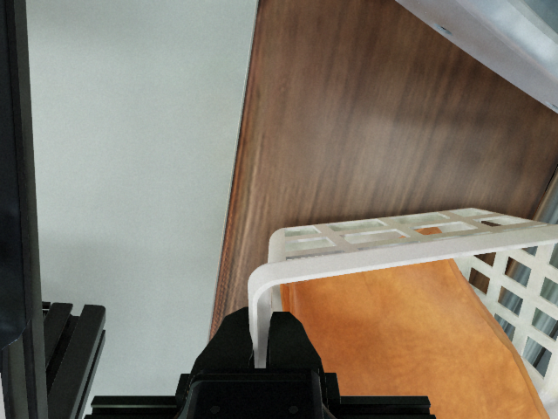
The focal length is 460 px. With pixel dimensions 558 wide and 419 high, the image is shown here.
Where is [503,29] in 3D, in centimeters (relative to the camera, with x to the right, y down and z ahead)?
(3.8, -3.0, 7.7)

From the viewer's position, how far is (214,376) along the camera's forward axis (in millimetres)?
102

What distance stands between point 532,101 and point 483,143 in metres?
0.030

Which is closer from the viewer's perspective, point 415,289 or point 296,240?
point 296,240

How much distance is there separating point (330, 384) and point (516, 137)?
0.172 metres

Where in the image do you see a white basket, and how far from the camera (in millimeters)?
[347,250], 172 millimeters

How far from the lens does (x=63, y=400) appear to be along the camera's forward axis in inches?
10.82

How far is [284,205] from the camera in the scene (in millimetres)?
238

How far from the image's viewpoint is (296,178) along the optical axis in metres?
0.232

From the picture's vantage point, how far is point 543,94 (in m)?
0.113

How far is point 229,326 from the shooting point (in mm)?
158

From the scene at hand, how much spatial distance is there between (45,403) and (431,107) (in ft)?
0.753

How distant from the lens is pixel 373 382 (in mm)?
195

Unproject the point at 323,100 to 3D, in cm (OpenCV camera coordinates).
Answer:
(2.1, -5.1, 21.5)

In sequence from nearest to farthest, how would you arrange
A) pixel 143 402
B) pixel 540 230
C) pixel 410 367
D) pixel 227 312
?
1. pixel 143 402
2. pixel 540 230
3. pixel 410 367
4. pixel 227 312

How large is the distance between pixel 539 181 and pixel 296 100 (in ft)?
0.470

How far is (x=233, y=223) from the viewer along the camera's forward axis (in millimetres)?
239

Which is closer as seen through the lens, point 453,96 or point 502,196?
point 453,96
